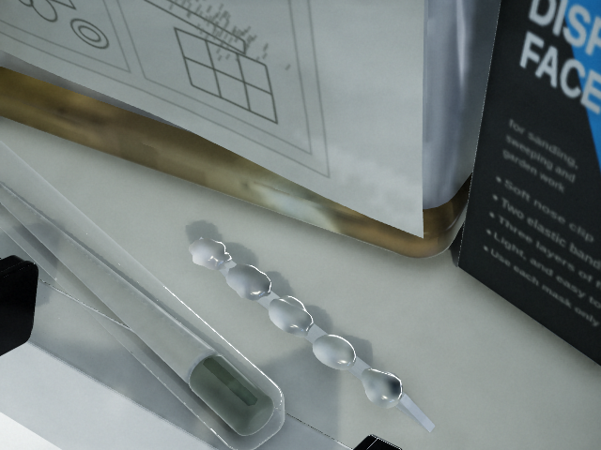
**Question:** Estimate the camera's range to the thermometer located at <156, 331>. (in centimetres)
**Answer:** 28.6

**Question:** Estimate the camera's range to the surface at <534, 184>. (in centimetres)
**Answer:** 27.0

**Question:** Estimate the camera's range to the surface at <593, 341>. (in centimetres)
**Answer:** 28.6

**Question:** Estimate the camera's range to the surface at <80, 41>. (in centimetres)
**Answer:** 31.7

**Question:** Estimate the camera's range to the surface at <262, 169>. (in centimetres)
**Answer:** 32.6

